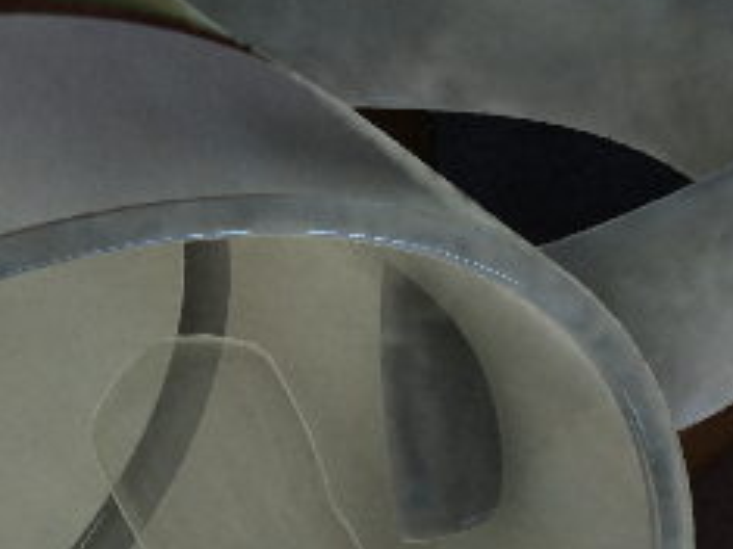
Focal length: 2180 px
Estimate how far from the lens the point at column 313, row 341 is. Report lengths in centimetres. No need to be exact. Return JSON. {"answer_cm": 15}
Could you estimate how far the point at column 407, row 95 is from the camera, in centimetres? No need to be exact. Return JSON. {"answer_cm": 18}
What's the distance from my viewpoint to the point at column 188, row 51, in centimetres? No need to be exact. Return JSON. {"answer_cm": 11}
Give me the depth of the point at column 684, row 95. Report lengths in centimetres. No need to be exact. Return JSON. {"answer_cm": 17}
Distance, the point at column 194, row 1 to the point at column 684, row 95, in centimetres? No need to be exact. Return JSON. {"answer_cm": 4}
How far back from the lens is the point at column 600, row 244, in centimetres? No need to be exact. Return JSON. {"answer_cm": 14}
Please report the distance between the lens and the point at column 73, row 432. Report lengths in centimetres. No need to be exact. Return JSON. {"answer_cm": 18}
